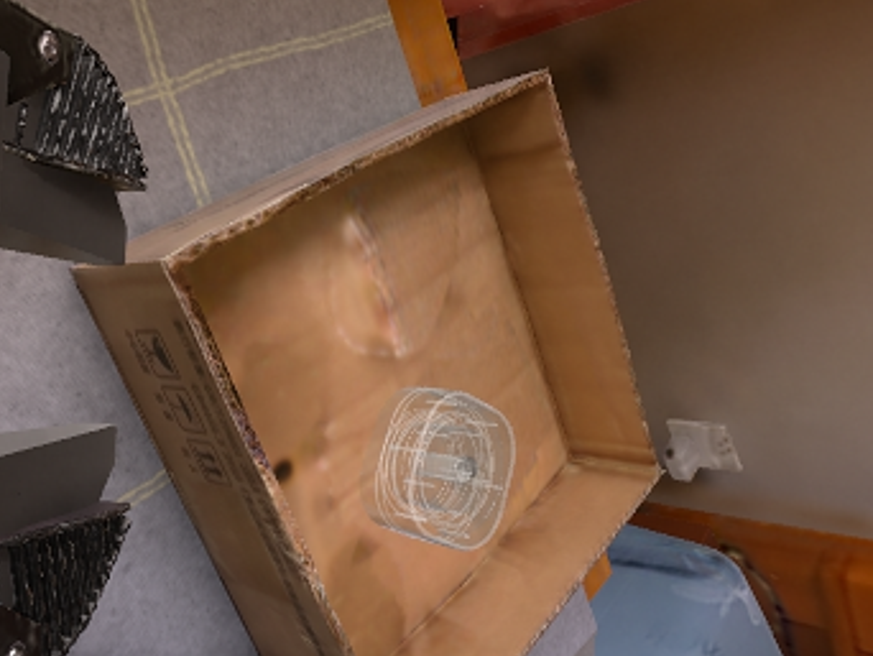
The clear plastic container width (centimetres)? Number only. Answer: 7.8
